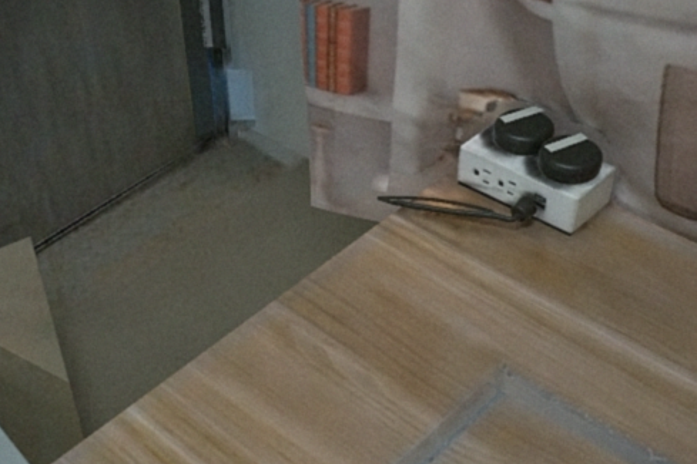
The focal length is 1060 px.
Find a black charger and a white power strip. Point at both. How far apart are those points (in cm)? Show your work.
Black charger: pixel (576, 155), depth ≈ 102.4 cm
White power strip: pixel (501, 182), depth ≈ 107.3 cm
Offset in the image plane ≈ 6.4 cm
Depth offset = 107.3 − 102.4 = 4.9 cm
Total distance = √(offset in the image plane² + depth offset²) = √(6.4² + 4.9²) = 8.1 cm
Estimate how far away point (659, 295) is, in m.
0.98
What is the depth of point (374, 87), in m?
1.16
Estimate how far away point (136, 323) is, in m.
2.25
